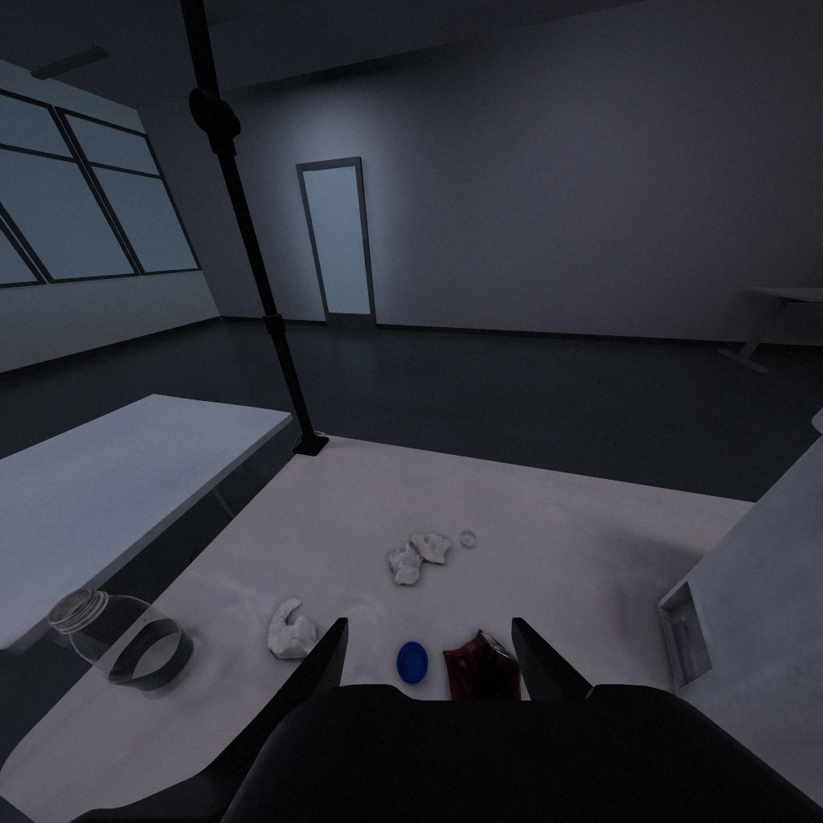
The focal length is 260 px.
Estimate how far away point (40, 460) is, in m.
0.674
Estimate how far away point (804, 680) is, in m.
0.190
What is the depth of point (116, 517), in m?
0.525
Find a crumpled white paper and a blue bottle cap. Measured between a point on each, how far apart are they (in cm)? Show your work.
Crumpled white paper: at (415, 554), depth ≈ 44.2 cm
Blue bottle cap: at (414, 654), depth ≈ 33.7 cm
Difference in the image plane ≈ 7.4 cm
Depth difference = 44.2 - 33.7 = 10.5 cm
Distance = √(difference in the image plane² + depth difference²) = √(7.4² + 10.5²) = 12.8 cm
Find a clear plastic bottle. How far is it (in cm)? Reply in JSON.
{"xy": [100, 630], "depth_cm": 24.3}
